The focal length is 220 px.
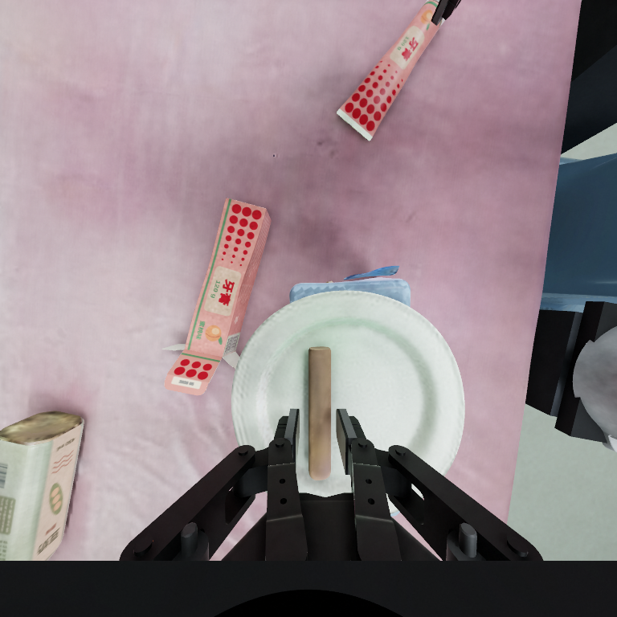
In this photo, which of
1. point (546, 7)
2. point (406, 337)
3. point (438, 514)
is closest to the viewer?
point (438, 514)

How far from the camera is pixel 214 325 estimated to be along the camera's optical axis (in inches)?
9.93

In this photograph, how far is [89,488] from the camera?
0.978 feet

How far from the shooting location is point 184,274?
0.931ft

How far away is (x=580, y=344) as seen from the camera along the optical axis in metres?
0.283

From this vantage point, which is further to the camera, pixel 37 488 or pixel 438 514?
pixel 37 488

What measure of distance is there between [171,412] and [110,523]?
6.95 inches

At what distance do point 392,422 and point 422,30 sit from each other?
0.411 meters

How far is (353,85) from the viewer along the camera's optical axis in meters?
0.272

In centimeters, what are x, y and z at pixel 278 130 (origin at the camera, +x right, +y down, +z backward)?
(-3.7, -22.0, -27.5)

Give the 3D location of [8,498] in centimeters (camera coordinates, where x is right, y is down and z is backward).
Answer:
(-31.9, 20.2, -23.6)

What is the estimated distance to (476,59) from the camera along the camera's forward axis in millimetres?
270

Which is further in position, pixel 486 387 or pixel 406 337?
pixel 486 387

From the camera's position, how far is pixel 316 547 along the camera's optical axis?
2.84 inches

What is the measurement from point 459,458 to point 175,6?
2.192 feet

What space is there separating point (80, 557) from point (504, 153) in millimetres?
766

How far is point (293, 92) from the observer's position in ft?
0.894
